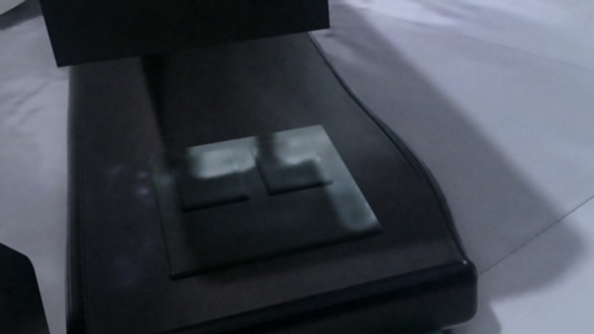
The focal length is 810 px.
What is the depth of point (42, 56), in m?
0.15
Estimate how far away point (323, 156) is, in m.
0.10
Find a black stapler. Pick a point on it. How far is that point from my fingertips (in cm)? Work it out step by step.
Where the fingertips would meet: pixel (360, 302), depth ≈ 7.9 cm
Black stapler: pixel (238, 224), depth ≈ 8.5 cm
Forward = object depth - fingertip depth = 8.5 - 7.9 = 0.6 cm
Right of the fingertips ≈ -1.3 cm
Down from the fingertips ≈ -0.8 cm
Straight-line distance = sqrt(forward^2 + right^2 + down^2) = sqrt(0.6^2 + (-1.3)^2 + (-0.8)^2) = 1.6 cm
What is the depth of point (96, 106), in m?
0.11
